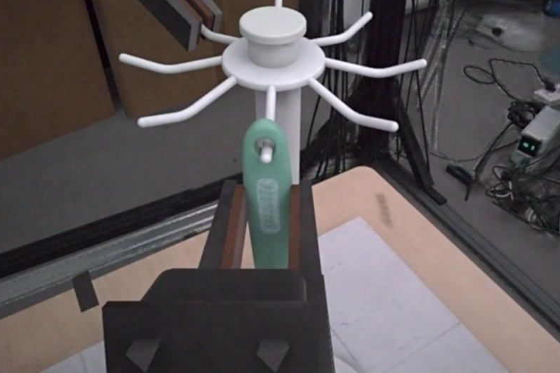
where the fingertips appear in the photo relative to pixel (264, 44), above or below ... below
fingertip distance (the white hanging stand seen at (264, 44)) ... 5.5 cm
